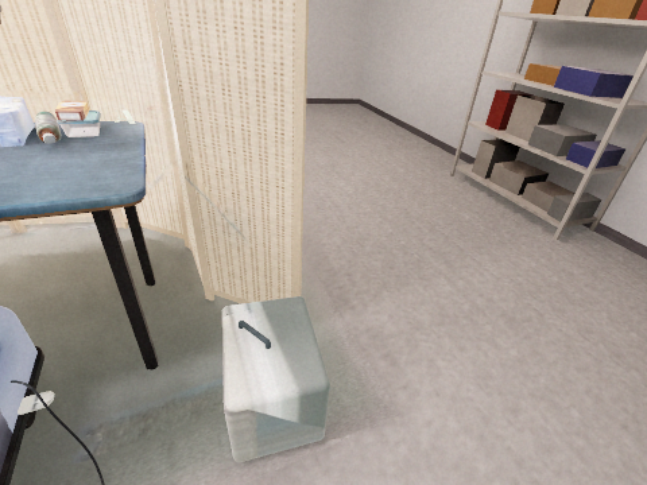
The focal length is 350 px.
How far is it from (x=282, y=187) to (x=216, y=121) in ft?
1.010

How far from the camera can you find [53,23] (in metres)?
1.656

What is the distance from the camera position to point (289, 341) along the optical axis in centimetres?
114.1

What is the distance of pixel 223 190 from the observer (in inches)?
53.04

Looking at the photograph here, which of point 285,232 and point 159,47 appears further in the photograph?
point 159,47

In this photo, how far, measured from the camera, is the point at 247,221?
1378 millimetres

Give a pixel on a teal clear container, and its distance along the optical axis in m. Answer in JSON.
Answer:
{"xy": [82, 131], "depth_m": 1.262}

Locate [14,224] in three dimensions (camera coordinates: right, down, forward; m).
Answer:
(-1.727, -0.099, 2.076)

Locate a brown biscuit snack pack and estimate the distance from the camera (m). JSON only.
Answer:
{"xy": [62, 108], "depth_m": 1.238}

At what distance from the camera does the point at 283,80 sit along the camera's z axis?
1.038m

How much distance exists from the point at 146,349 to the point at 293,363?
61.4 centimetres

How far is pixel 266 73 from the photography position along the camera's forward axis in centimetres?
105.0

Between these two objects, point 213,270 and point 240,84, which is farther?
point 213,270

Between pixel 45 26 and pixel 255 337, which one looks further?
pixel 45 26

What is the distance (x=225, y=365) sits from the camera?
106.1cm

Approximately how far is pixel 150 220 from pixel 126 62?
0.825 metres

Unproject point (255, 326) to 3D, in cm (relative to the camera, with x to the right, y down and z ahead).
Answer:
(-23.5, 28.5, 118.7)

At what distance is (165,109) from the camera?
1.696 m

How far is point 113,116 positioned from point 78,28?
37.3 centimetres
